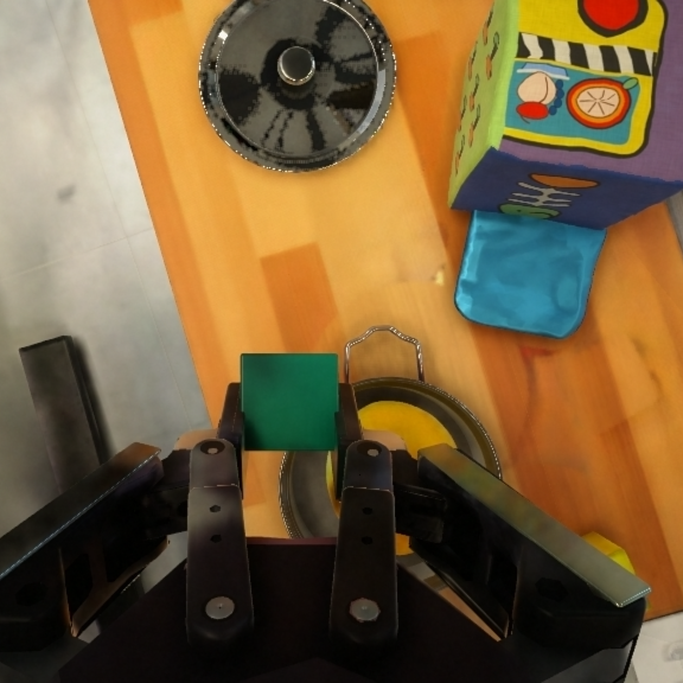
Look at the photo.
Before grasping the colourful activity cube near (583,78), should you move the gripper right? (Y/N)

Y

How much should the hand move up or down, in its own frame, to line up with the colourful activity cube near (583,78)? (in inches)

up by 4.1 in

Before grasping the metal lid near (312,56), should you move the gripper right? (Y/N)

Y

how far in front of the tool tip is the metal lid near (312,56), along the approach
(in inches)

~5.7 in

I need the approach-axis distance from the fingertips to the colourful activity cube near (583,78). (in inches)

~2.4 in

